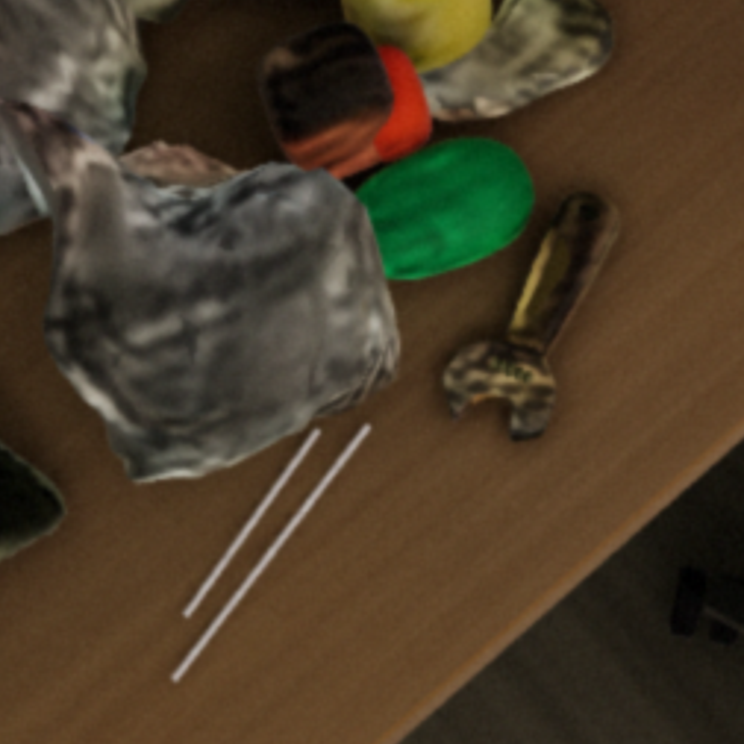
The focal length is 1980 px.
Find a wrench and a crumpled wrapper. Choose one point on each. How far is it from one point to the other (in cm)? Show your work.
Wrench: at (513, 380), depth ~ 88.0 cm
Crumpled wrapper: at (536, 30), depth ~ 92.8 cm
Difference in the image plane ~ 16.7 cm
Depth difference = 92.8 - 88.0 = 4.8 cm
Distance = sqrt(difference in the image plane**2 + depth difference**2) = sqrt(16.7**2 + 4.8**2) = 17.4 cm
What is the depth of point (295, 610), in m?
0.866
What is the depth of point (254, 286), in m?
0.791
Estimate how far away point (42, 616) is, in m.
0.867
